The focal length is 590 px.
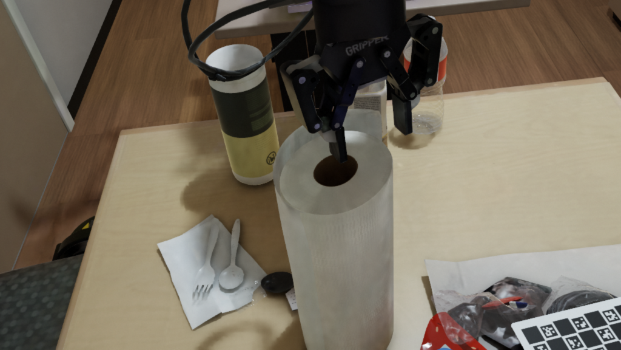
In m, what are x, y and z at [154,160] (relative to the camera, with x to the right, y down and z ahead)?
(-0.273, -0.025, 1.030)

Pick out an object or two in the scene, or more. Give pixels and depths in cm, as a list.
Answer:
- white plastic spoon [232, 281]: 82.0 cm
- black plastic spoon [272, 284]: 81.2 cm
- small clear wrapper [248, 301]: 79.0 cm

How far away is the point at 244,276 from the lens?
2.714ft

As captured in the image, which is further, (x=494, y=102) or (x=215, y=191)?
(x=494, y=102)

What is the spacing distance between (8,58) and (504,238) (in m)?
1.805

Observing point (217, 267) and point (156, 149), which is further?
point (156, 149)

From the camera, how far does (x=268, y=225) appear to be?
894 mm

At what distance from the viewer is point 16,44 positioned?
2.054 m

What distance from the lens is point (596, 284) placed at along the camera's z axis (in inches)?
29.81

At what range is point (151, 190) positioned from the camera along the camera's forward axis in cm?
97.7

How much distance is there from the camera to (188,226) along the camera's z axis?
2.986ft

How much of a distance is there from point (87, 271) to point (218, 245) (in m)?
0.196

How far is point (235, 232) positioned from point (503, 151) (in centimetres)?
44.7

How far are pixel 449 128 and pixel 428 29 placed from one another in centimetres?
54.0

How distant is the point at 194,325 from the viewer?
0.777 m

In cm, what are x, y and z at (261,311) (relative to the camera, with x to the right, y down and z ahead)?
(-6.5, 18.1, 78.6)

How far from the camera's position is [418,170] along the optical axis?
3.095 feet

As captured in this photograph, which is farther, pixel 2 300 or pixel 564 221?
pixel 2 300
